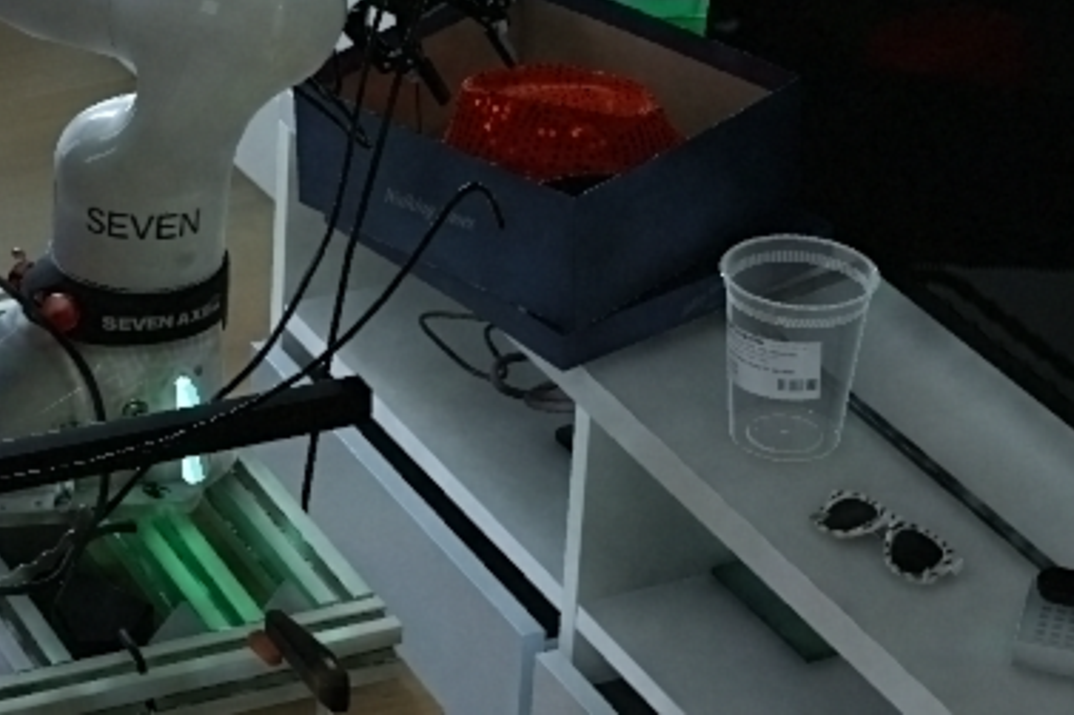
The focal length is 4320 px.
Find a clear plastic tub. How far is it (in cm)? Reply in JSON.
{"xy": [804, 309], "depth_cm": 310.5}
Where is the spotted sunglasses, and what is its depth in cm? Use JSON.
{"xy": [907, 556], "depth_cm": 304.9}
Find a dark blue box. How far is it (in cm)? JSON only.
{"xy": [659, 317], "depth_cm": 332.9}
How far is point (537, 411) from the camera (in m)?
3.638
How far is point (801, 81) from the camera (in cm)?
339.4
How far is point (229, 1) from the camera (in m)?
2.613
